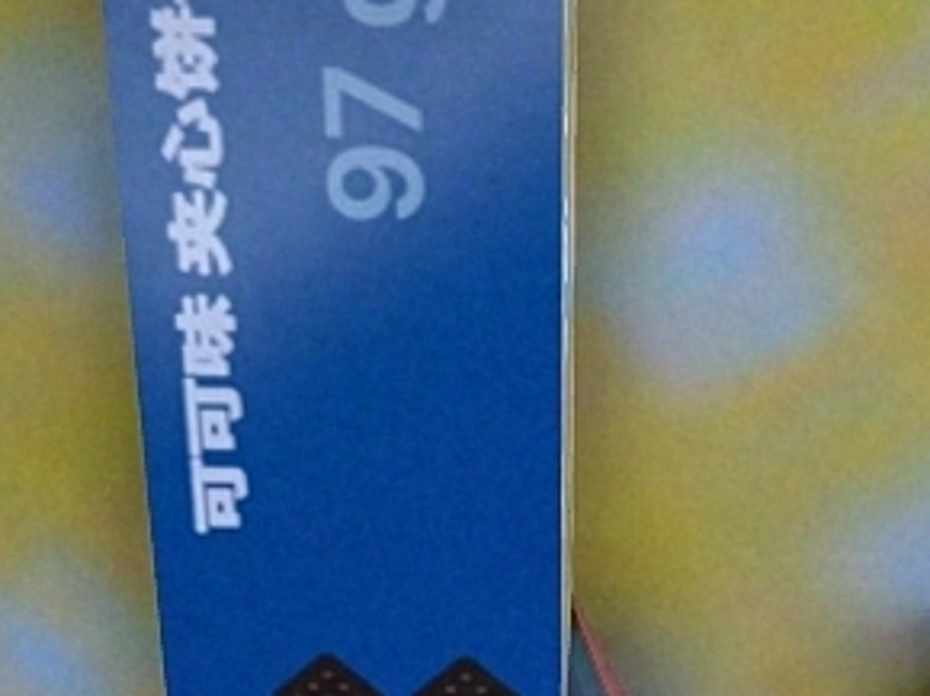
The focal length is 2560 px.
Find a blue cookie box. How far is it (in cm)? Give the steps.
Pixel: (421, 174)
Edge pixels: (128, 289), (573, 259)
Apparent size = sqrt((573 - 128)**2 + (289 - 259)**2) = 446 px
True size ~ 4.7 cm
Depth = focal length * true size / apparent size = 2560 * 4.7 / 446 = 27.0 cm
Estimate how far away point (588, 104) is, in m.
0.311
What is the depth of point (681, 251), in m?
0.321
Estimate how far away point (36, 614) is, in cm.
35.0
